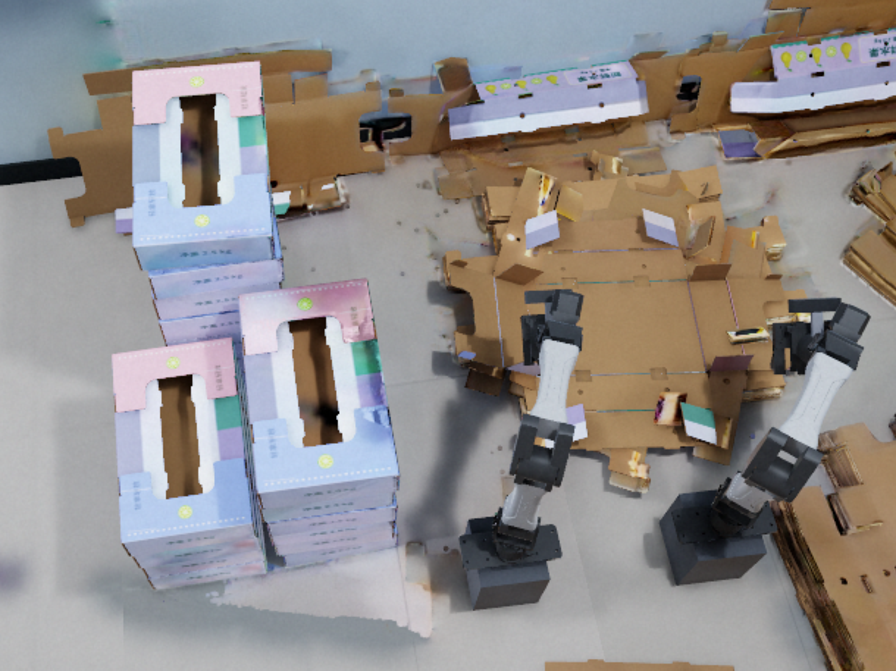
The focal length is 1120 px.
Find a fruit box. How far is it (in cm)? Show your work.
Location: (294, 411)
Opposite edges: (302, 286), (330, 500)
Apparent size = √((330 − 302)² + (500 − 286)²) = 216 px
Actual size ≈ 40.7 cm
Distance from the camera = focal length × actual size / apparent size = 1120 × 40.7 / 216 = 211.0 cm
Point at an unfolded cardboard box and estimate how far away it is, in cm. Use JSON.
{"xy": [620, 348], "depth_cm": 262.4}
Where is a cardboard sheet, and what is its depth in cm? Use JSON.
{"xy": [854, 62], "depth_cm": 283.9}
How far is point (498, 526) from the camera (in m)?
2.160
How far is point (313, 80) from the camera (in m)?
2.775
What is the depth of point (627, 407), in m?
2.549
